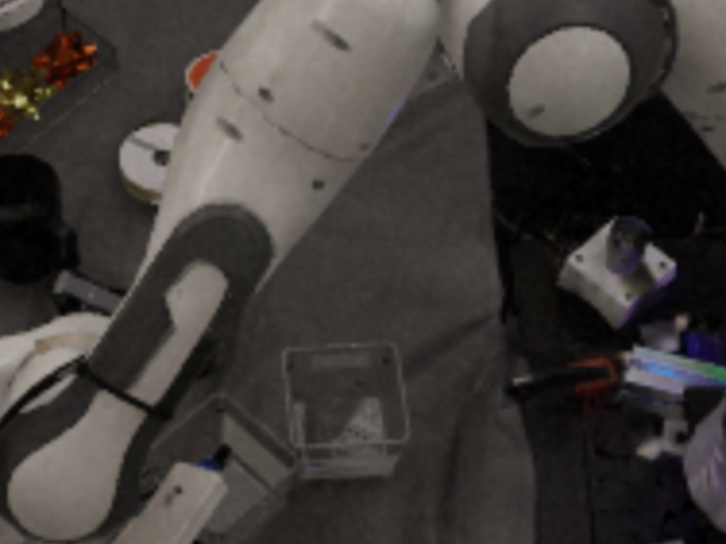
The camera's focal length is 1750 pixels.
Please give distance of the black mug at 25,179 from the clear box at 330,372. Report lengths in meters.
about 0.34 meters
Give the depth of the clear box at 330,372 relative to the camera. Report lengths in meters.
about 1.53 meters
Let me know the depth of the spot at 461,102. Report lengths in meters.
about 1.78 meters
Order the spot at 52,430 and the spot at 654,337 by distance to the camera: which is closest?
the spot at 52,430
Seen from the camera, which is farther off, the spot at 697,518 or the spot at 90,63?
the spot at 90,63
